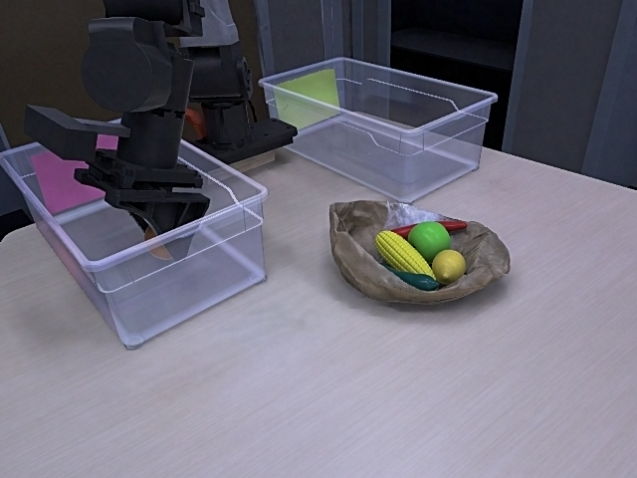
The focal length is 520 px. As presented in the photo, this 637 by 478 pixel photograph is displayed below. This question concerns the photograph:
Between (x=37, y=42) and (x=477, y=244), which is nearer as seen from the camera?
(x=477, y=244)

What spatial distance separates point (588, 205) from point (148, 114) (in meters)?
0.524

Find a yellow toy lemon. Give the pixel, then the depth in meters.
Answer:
(451, 265), 0.504 meters

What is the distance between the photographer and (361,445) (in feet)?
1.255

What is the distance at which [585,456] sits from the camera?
0.365 m

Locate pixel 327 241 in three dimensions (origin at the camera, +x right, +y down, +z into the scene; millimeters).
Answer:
(11, 3, 611)

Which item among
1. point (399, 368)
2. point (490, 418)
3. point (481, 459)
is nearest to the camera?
point (481, 459)

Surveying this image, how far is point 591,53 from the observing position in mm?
1704

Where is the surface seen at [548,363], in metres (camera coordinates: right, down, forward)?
(0.194, 0.105, 0.437)

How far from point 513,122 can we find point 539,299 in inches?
66.16

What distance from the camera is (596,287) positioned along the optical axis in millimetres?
515

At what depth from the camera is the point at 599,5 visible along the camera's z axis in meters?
1.630

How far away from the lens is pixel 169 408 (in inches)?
16.56

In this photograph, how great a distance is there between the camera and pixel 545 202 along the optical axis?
2.154 feet

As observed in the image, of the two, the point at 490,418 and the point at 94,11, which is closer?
the point at 490,418

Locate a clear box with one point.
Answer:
[364,122]

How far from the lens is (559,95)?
1.840 m

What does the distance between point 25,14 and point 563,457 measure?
1.721 meters

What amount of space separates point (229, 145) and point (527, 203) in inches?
15.84
